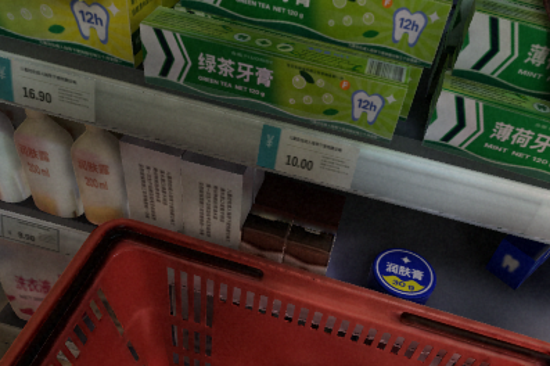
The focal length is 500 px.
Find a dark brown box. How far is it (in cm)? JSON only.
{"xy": [263, 225], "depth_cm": 50.0}
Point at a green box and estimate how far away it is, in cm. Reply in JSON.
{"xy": [504, 32], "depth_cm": 32.1}
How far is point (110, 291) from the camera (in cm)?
50.4
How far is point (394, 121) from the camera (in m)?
0.35
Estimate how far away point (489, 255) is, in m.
0.59
